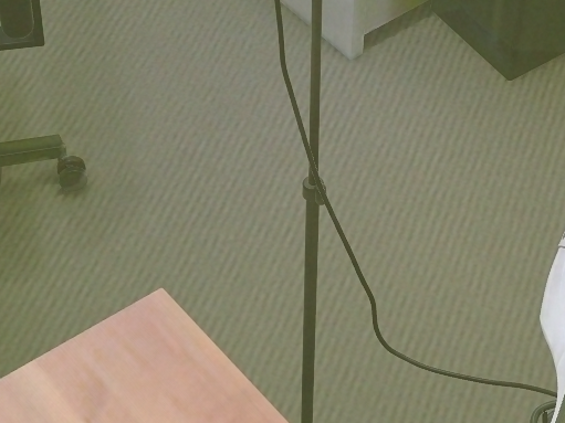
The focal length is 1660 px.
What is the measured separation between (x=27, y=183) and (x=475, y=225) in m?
0.846

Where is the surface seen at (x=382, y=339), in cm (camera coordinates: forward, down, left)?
(202.1, 15.6, -12.1)

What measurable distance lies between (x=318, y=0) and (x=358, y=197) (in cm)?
141.2

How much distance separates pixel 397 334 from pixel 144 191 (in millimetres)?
572

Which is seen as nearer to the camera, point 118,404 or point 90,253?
point 118,404

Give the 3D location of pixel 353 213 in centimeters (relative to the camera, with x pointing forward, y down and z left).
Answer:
(310.8, 0.4, -13.2)

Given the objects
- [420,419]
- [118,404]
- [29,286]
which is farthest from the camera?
[29,286]

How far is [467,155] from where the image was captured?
321.6 centimetres

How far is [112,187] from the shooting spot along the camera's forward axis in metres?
3.146

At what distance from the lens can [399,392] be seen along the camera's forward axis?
9.284 feet

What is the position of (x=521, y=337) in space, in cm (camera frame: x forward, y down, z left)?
(291.4, 22.2, -42.0)

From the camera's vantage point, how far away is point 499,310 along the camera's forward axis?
9.691 ft

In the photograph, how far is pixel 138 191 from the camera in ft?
10.300

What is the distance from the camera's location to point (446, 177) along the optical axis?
317.5 cm

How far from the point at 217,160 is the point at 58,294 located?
43.2 cm

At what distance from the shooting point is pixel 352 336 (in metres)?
2.911

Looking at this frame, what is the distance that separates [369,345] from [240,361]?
0.228m

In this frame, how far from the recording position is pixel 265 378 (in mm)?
2848

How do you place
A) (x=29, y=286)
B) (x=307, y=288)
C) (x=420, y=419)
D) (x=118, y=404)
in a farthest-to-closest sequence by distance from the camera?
(x=29, y=286) > (x=420, y=419) > (x=307, y=288) > (x=118, y=404)

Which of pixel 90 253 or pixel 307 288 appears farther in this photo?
pixel 90 253

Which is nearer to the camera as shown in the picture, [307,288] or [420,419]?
[307,288]

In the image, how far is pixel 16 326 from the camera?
114.88 inches

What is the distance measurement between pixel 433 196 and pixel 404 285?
232 millimetres
